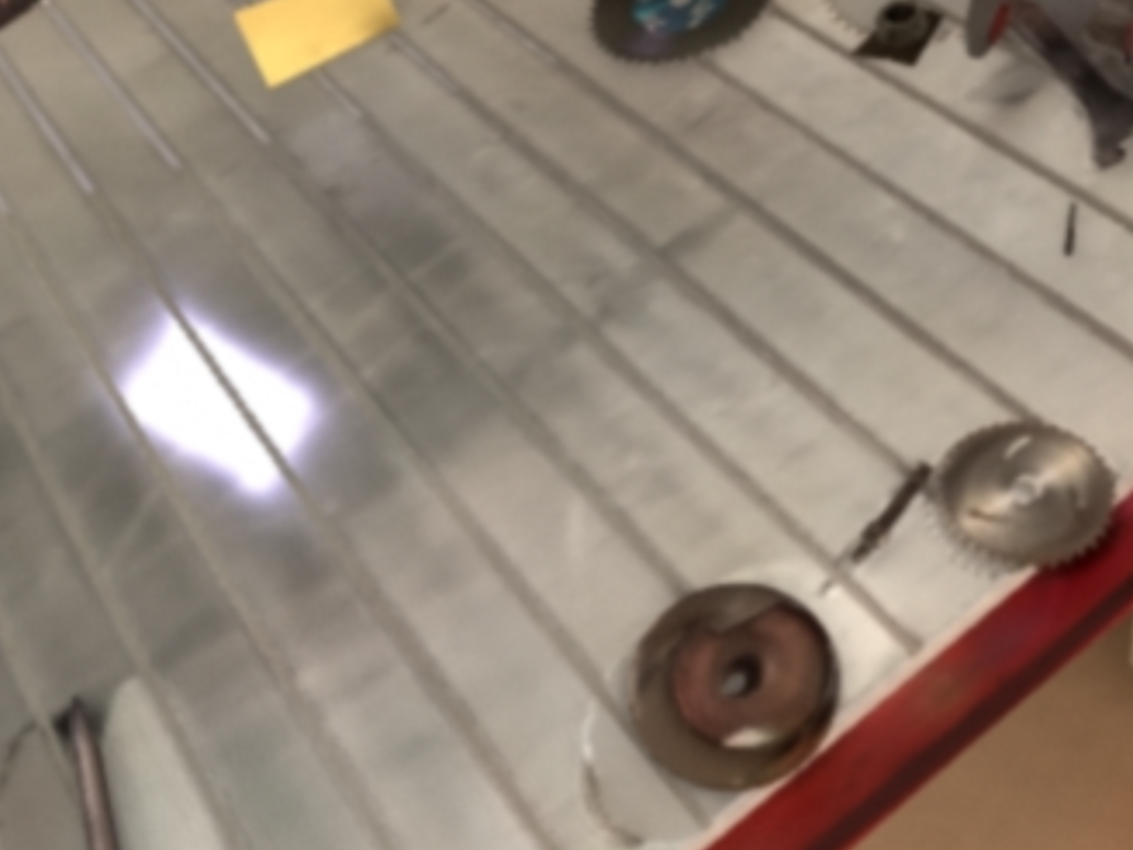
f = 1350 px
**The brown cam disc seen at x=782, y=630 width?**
~10.6cm

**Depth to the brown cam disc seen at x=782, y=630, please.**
~89.9cm

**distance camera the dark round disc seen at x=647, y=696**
~91.4cm

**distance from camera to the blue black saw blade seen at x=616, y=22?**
~135.1cm

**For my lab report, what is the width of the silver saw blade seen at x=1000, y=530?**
~11.4cm

